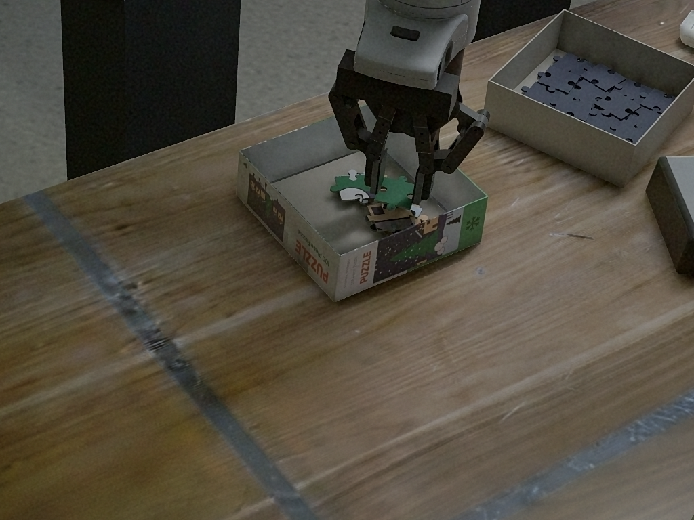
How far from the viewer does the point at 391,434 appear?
1270 mm

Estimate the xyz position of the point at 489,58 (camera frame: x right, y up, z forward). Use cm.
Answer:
(14.0, 19.9, 164.4)

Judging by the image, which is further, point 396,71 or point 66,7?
point 66,7

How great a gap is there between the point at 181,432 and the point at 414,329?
0.22 meters

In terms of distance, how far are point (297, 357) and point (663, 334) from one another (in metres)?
0.30

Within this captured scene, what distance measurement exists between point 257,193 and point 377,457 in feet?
0.93

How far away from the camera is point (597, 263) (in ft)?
4.70

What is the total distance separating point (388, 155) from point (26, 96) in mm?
1561

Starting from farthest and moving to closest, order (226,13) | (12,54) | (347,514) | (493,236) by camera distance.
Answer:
(12,54)
(226,13)
(493,236)
(347,514)

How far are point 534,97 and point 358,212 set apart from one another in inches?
9.56

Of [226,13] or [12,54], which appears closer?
[226,13]

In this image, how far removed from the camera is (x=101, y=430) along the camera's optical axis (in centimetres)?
124.8

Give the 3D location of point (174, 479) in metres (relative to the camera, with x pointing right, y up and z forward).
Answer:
(-0.126, -0.160, 1.220)

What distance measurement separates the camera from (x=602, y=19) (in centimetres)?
171.2

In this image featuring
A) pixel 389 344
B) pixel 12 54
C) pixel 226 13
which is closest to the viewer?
pixel 389 344

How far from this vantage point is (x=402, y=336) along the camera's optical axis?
134.9cm

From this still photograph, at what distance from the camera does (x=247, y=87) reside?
3.02 meters

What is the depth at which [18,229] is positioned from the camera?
55.26 inches

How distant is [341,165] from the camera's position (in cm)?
149.1

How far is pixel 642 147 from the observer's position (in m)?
1.50

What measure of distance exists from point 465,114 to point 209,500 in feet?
1.25

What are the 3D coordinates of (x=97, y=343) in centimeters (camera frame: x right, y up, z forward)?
(-19.6, -6.6, 131.4)

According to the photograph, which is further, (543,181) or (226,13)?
(226,13)
